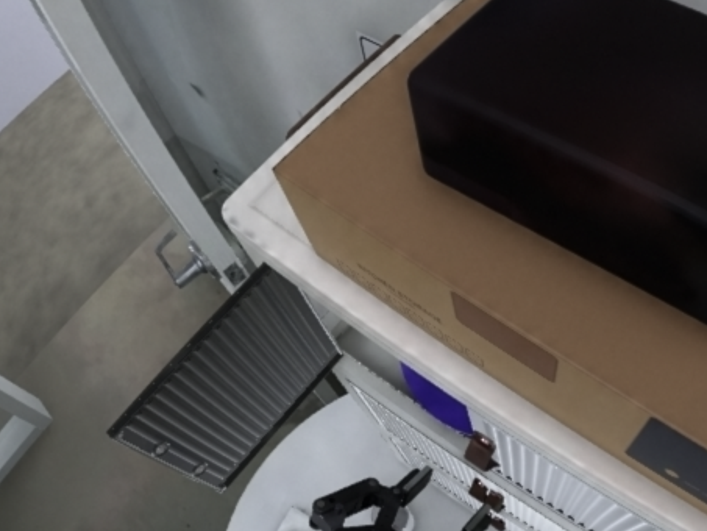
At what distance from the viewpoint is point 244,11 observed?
0.979m

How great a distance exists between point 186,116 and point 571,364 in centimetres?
165.9

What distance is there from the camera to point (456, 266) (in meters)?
0.301

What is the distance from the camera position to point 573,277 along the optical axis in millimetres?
284

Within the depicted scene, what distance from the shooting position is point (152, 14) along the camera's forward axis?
1.326 m

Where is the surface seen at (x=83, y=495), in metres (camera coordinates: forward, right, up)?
(2.047, -0.985, -0.811)

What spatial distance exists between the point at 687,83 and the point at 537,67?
0.066m

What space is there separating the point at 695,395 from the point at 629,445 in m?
0.063

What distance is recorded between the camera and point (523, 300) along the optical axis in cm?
28.4

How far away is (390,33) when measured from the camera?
735 millimetres

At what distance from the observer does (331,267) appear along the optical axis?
43.2 centimetres

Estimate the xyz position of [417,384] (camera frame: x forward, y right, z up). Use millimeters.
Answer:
(621, 62, -119)

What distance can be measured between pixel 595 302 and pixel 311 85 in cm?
81.4

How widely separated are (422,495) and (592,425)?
880 millimetres

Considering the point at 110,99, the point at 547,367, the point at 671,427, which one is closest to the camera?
the point at 671,427

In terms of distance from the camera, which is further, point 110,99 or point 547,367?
point 110,99

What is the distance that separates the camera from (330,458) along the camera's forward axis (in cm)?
119.5

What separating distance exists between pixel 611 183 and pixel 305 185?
0.570 feet

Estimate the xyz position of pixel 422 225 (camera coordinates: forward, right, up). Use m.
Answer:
(0.317, 0.034, 0.020)

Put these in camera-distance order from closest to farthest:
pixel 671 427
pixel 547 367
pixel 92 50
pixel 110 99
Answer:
pixel 671 427 < pixel 547 367 < pixel 92 50 < pixel 110 99

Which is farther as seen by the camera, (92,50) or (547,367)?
(92,50)

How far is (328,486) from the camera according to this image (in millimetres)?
1168
